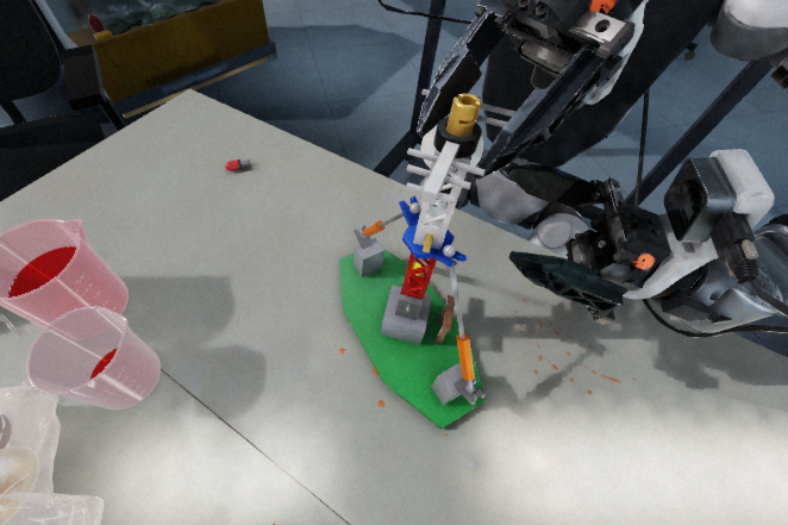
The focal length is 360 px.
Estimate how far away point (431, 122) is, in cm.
22.3
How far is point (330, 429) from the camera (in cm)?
36.5
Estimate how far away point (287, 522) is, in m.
0.321
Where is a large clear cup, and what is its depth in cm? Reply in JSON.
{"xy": [22, 268], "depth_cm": 39.2}
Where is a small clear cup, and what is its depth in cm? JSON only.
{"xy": [85, 342], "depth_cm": 36.3}
